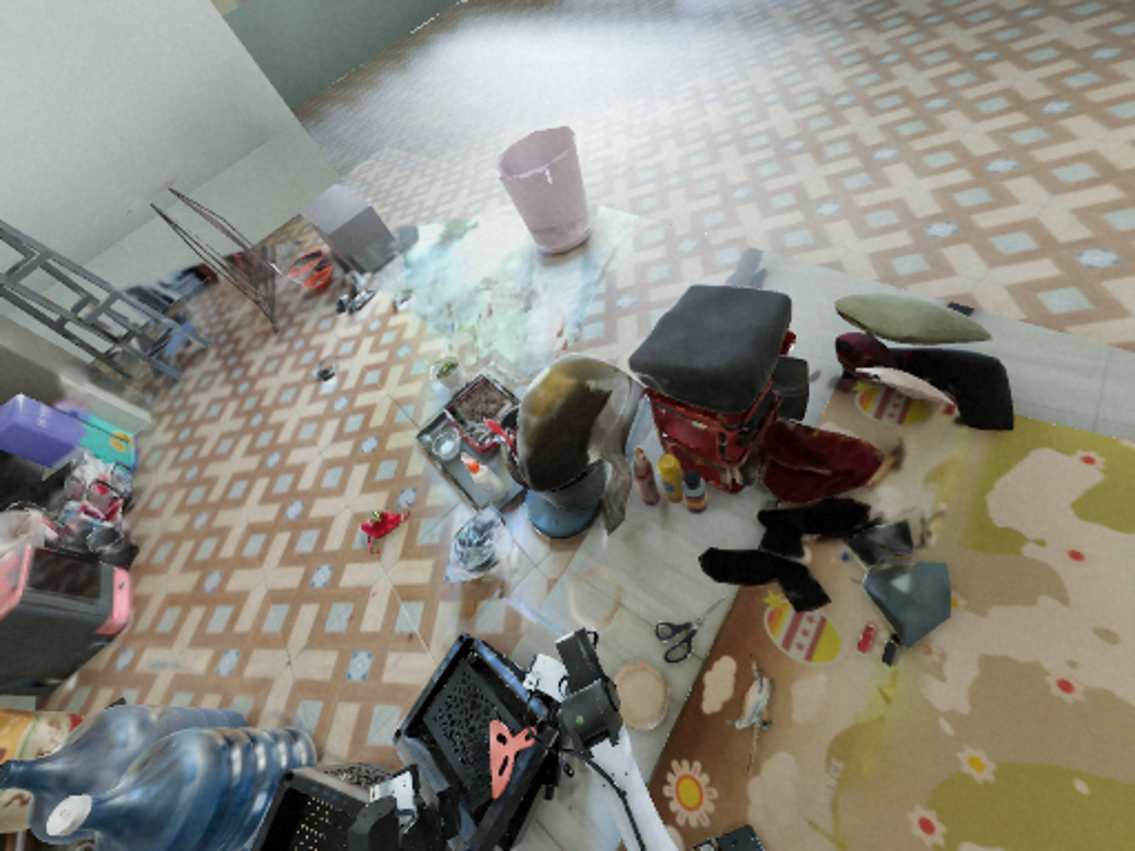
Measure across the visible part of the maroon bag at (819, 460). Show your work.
True size ≈ 19.8 cm
Edge pixels: (808, 502), (827, 430)
Size in pixels = sqrt((827 - 808)^2 + (502 - 430)^2) = 74 px
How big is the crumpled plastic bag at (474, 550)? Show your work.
True size ≈ 21.9 cm
Edge pixels: (454, 571), (505, 520)
Size in pixels = sqrt((505 - 454)^2 + (571 - 520)^2) = 72 px
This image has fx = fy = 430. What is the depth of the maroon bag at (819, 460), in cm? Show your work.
Distance = focal length * true size / size in pixels = 430 * 19.8 / 74 = 115.1 cm
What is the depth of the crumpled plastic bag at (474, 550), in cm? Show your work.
Distance = focal length * true size / size in pixels = 430 * 21.9 / 72 = 130.8 cm
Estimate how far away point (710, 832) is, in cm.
87.6
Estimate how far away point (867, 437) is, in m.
1.21
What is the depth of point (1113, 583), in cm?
88.6
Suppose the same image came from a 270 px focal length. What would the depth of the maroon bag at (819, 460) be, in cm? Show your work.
Distance = focal length * true size / size in pixels = 270 * 19.8 / 74 = 72.2 cm
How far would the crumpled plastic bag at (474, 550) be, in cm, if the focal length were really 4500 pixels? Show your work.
Distance = focal length * true size / size in pixels = 4500 * 21.9 / 72 = 1368.8 cm
